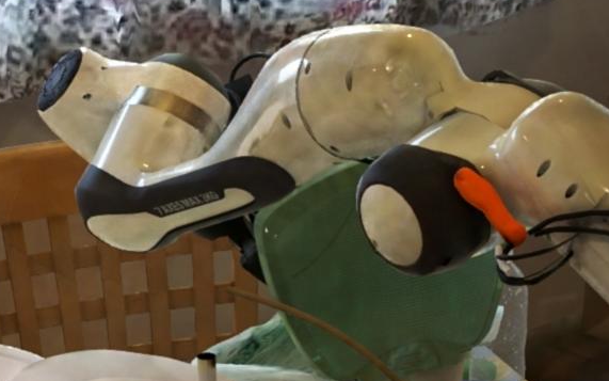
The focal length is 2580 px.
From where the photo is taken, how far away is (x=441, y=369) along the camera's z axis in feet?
8.16

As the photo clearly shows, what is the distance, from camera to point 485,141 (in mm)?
1997

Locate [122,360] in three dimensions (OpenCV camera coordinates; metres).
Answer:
(-0.161, 0.150, 2.282)

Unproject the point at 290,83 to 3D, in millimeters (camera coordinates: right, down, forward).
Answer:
(-11, -87, 2113)

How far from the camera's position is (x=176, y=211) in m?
2.23

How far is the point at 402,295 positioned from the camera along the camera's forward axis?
241.1 centimetres

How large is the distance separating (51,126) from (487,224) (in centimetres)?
55.9

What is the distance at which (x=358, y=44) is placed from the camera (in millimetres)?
2069

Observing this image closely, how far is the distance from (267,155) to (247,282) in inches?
42.02

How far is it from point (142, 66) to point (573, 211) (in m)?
0.56

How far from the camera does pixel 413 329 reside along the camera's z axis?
2.42 meters

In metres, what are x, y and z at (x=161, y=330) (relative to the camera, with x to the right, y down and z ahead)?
(-0.176, 0.173, 3.191)

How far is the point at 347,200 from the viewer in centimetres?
238.0

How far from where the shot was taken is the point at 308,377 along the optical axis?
2.41m

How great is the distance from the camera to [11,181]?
10.209ft

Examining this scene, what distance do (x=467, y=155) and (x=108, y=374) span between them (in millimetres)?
444
